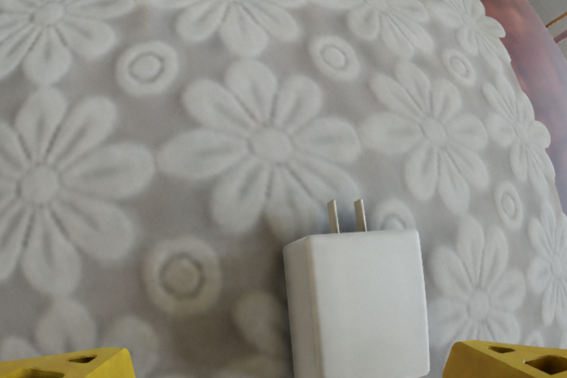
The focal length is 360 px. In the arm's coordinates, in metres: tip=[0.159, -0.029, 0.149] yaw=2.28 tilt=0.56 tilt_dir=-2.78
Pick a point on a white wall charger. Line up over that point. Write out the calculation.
White wall charger: at (364, 273)
Spot straight below the gripper: (246, 338)
Offset right in the picture ≈ 0.037 m
Offset up in the picture ≈ 0.025 m
Picture right, in the arm's axes = (cos(yaw), sin(yaw)) = (cos(2.28), sin(2.28)) = (-0.651, 0.759)
Picture up, in the arm's axes = (-sin(yaw), cos(yaw)) = (-0.759, -0.651)
Move = offset right · picture right + offset up · picture up = 0.037 · (-0.651, 0.759) + 0.025 · (-0.759, -0.651) = (-0.043, 0.012) m
Goal = tip + move = (0.159, -0.029) + (-0.043, 0.012) = (0.116, -0.017) m
Length of the move = √((-0.043)² + 0.012²) = 0.045 m
Lined up already (within 0.02 m)? 0.045 ≥ 0.02, so no
